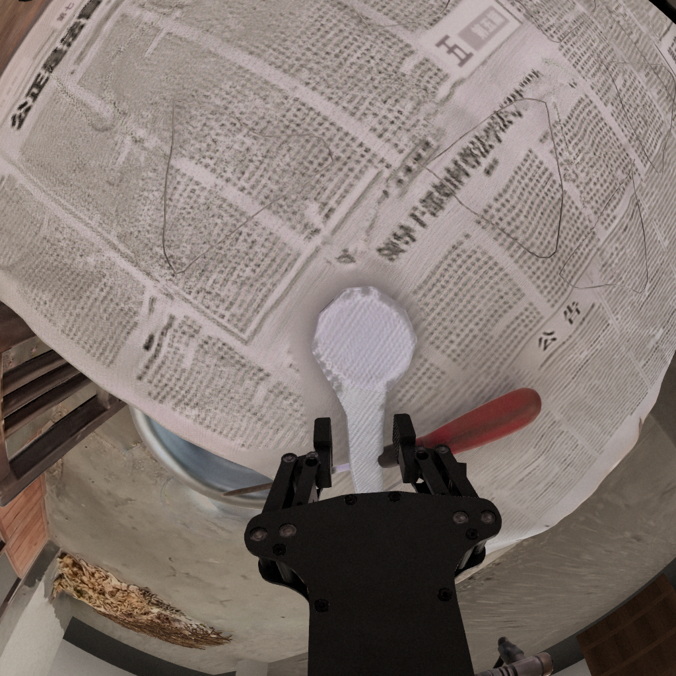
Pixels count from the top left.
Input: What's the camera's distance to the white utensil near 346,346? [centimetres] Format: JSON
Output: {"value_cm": 15.9}
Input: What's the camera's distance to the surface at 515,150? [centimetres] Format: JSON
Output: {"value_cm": 12.9}
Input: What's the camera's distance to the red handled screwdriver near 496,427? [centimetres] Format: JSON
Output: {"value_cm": 15.5}
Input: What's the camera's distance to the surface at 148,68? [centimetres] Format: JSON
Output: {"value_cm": 11.1}
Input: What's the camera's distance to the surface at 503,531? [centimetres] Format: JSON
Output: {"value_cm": 20.4}
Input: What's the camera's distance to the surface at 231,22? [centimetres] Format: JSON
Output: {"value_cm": 10.3}
